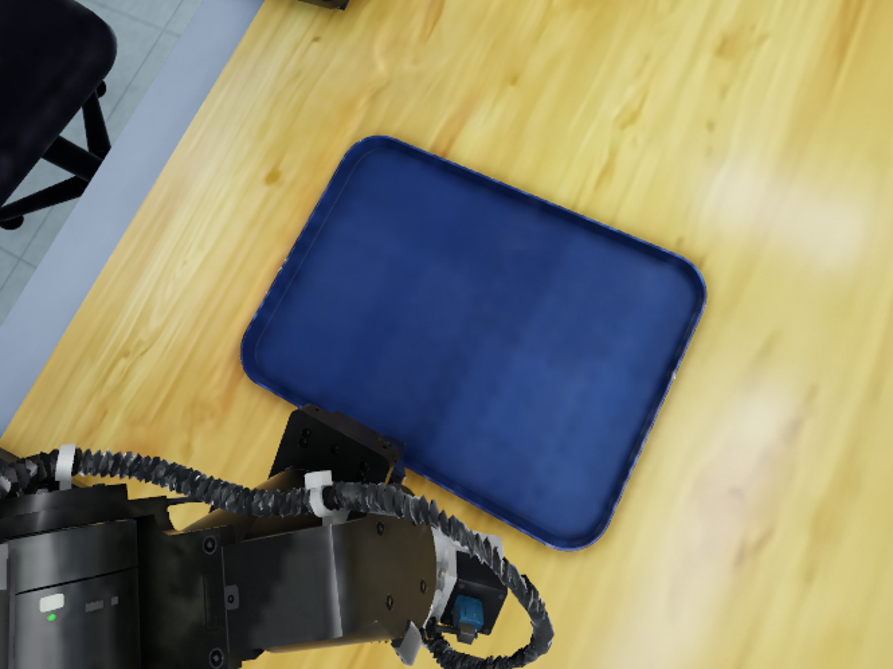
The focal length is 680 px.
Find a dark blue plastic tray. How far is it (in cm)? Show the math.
Pixel: (455, 366)
Edges: (287, 255), (655, 419)
Size in the image = sqrt((655 - 287)^2 + (419 - 255)^2) = 403 px
Physical size: about 30.2 cm
Distance from the camera = focal length * physical size / size in the image = 680 * 30.2 / 403 = 51.0 cm
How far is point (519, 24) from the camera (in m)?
0.56
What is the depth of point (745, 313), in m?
0.47
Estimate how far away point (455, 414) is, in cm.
48.2
